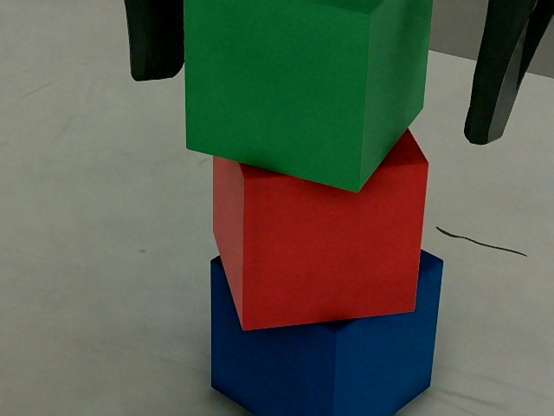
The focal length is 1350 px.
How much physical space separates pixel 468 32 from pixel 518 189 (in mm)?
231

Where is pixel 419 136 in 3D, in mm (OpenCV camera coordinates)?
(60, -30, 568)

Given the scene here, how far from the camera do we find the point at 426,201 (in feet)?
1.723

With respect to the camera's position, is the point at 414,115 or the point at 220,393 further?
the point at 220,393

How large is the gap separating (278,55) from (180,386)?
13.9cm

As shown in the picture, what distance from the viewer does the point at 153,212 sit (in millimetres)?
514

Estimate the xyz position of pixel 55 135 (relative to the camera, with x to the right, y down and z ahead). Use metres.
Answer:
(-0.092, -0.030, 0.561)

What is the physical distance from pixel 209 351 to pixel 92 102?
0.178m

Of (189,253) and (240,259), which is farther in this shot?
(189,253)

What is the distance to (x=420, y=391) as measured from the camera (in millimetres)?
427

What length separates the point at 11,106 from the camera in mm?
581

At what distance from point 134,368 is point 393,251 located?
0.110m

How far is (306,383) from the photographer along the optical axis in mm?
392

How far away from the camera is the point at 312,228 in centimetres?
35.9

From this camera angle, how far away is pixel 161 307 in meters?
0.464

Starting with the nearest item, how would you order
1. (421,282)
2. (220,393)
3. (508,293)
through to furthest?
(421,282), (220,393), (508,293)

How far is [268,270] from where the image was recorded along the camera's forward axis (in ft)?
1.194
